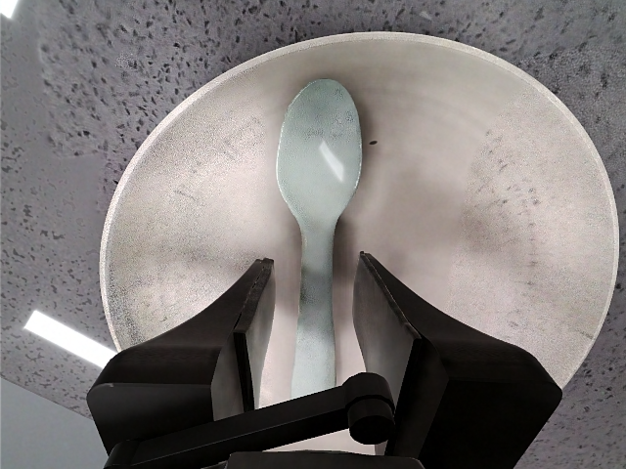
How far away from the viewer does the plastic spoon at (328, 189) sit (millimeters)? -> 127mm
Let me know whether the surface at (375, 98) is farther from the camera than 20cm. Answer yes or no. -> no
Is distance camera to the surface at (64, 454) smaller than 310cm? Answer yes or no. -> yes
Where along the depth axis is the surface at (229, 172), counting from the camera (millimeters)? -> 126mm
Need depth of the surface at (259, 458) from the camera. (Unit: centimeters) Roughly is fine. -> 4cm
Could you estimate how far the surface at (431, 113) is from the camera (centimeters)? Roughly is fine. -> 12cm
